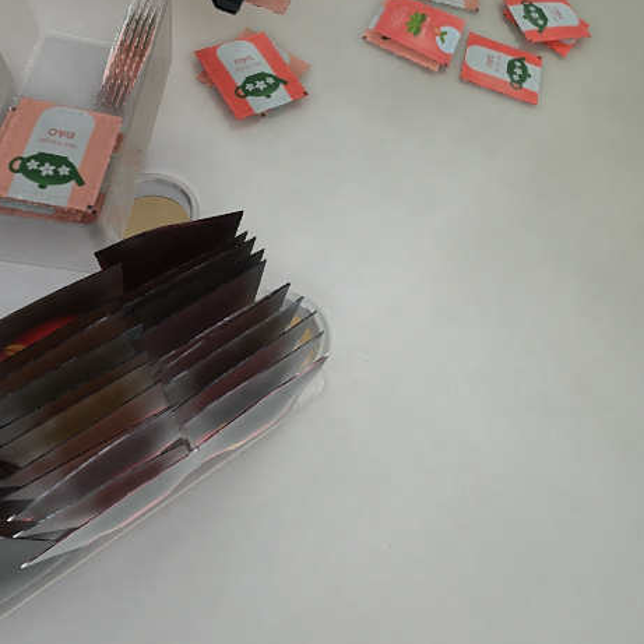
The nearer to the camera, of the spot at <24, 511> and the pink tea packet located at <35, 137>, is the spot at <24, 511>.
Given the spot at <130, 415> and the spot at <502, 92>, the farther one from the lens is the spot at <502, 92>.
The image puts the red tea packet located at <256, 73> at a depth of 40.5 cm.
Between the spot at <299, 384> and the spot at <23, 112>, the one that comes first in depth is the spot at <299, 384>.
